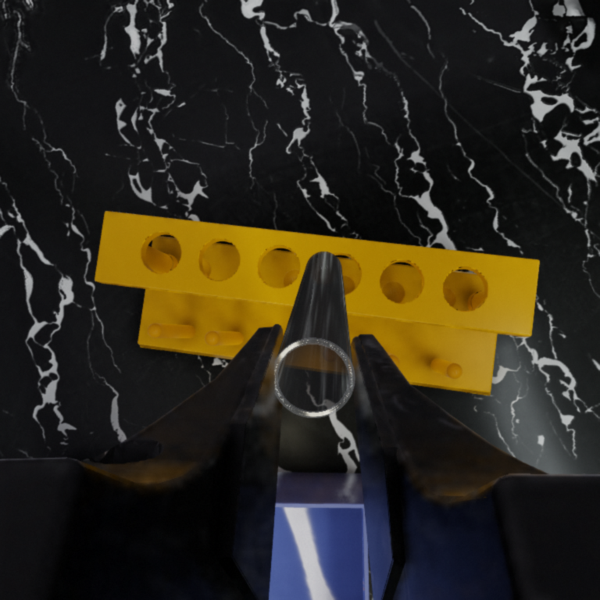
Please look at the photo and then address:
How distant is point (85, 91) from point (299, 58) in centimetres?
15.5

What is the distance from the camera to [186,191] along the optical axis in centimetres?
40.8

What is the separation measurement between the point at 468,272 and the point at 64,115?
0.999 ft

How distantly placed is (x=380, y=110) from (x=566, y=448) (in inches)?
9.91

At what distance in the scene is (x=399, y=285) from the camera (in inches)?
14.81

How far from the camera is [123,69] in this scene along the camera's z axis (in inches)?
16.47

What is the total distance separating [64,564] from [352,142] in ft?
1.268

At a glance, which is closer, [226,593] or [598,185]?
[226,593]

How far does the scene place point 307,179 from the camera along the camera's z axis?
1.311 feet

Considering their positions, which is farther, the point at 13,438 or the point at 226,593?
the point at 13,438

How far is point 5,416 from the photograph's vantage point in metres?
0.410

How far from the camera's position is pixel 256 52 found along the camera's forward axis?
1.342 feet

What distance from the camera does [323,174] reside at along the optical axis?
39.9 cm

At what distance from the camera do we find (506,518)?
34 millimetres

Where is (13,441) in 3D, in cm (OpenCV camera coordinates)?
(-20.0, 9.9, 40.9)

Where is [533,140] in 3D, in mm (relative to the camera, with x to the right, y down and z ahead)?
(154, -105, 386)

